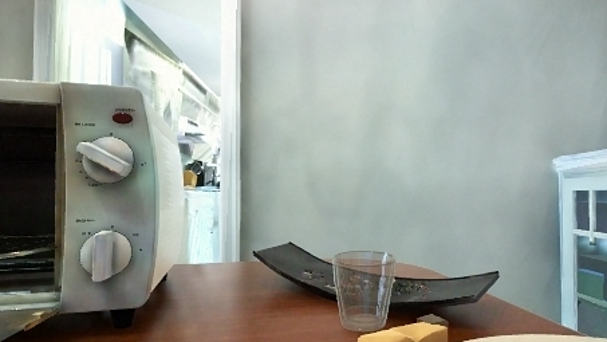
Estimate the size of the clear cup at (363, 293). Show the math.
True size ≈ 7.2 cm
Edge pixels: (363, 251), (363, 331)
Size in pixels = 331 - 251 = 80 px
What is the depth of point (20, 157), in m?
0.452
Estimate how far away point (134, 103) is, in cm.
29.4
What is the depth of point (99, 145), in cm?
28.2
